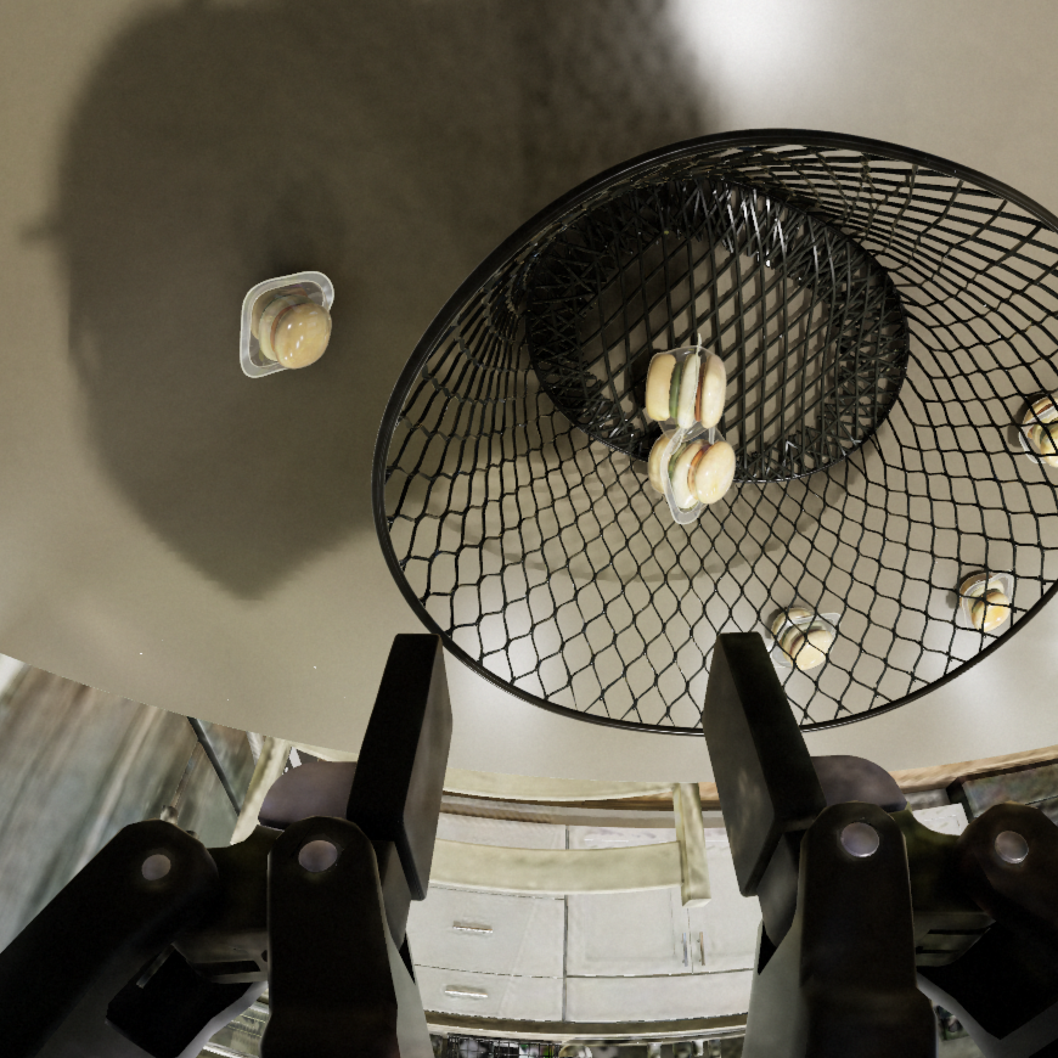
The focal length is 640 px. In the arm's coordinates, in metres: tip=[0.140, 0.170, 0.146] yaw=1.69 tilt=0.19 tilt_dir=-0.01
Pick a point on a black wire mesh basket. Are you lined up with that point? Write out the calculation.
Black wire mesh basket: at (579, 202)
Spot straight below the gripper: (576, 335)
Offset right in the picture ≈ -0.002 m
Offset up in the picture ≈ 0.068 m
Picture right, in the arm's axes = (cos(yaw), sin(yaw)) = (cos(1.69), sin(1.69)) = (-0.119, 0.993)
Picture up, in the arm's axes = (-sin(yaw), cos(yaw)) = (-0.993, -0.119)
Move = offset right × picture right + offset up × picture up = -0.002 × (-0.119, 0.993) + 0.068 × (-0.993, -0.119) = (-0.067, -0.010) m
Goal = tip + move = (0.140, 0.170) + (-0.067, -0.010) = (0.073, 0.160) m
Distance to move = √((-0.067)² + (-0.010)²) = 0.068 m
Lined up (within 0.02 m)? 0.068 ≥ 0.02, so no
